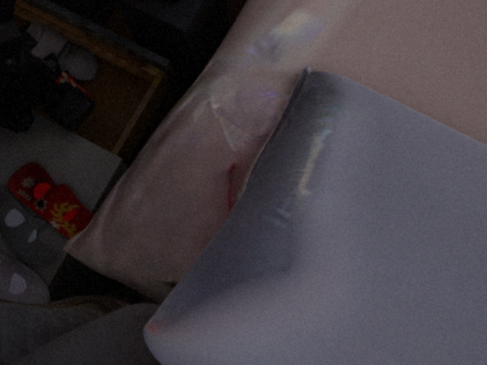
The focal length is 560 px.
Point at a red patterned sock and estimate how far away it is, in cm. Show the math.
Location: (61, 217)
Opposite edges: (38, 214), (63, 183)
Apparent size = sqrt((63 - 38)^2 + (214 - 183)^2) = 40 px
Physical size ≈ 6.1 cm
Depth = focal length * physical size / apparent size = 560 * 6.1 / 40 = 85.4 cm
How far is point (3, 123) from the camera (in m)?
0.845
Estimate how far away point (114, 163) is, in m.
0.895
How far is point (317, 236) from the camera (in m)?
0.363
